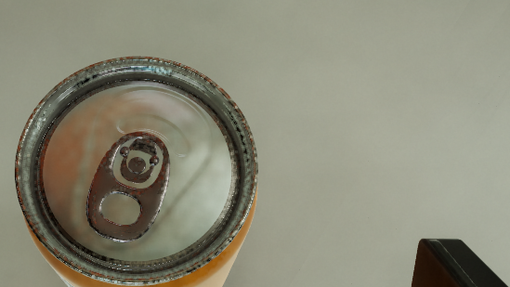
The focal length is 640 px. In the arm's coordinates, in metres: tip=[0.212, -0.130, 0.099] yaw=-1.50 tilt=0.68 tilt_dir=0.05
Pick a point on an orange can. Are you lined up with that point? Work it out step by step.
Orange can: at (167, 229)
Where the gripper would land if lowered straight down: (179, 265)
Error right in the image: about -0.003 m
Error up in the image: about 0.007 m
Image right, in the arm's axes = (cos(yaw), sin(yaw)) = (cos(-1.50), sin(-1.50)) = (0.071, -0.997)
Image up, in the arm's axes = (-sin(yaw), cos(yaw)) = (0.997, 0.071)
Move = error right * image right + error up * image up = -0.003 * (0.071, -0.997) + 0.007 * (0.997, 0.071) = (0.007, 0.003) m
New position = tip + move = (0.212, -0.130) + (0.007, 0.003) = (0.219, -0.127) m
Distance to move = sqrt(0.007^2 + 0.003^2) = 0.008 m
Lined up (within 0.02 m)? 0.008 < 0.02, so yes
